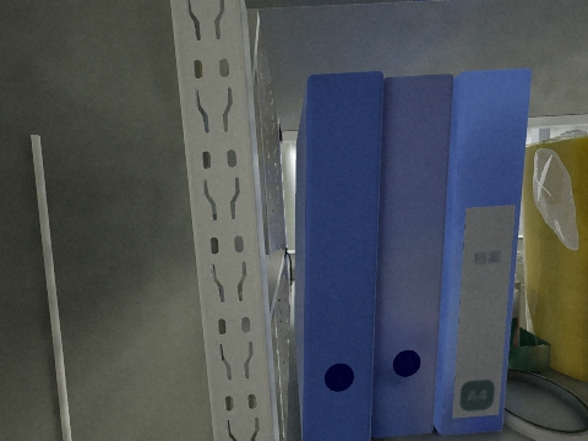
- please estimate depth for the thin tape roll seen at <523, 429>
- Approximately 222 mm
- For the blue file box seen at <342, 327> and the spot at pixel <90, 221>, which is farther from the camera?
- The spot at pixel <90, 221>
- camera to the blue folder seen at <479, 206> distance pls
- Approximately 209 mm
